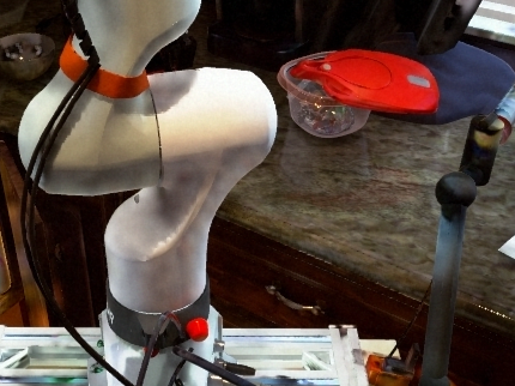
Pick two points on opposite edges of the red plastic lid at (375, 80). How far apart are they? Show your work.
Physical span ≈ 22.6 cm
Edge pixels: (292, 69), (438, 89)
Apparent span = √((438 - 292)² + (89 - 69)²) = 147 px
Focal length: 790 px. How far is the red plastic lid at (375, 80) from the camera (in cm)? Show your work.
Distance from the camera = focal length × physical span / apparent span = 790 × 22.6 / 147 = 121.5 cm
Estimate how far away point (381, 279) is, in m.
1.032
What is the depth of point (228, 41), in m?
1.496
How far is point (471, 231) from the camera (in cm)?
108.1
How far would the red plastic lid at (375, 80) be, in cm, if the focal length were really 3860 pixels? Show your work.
Distance from the camera = focal length × physical span / apparent span = 3860 × 22.6 / 147 = 593.4 cm
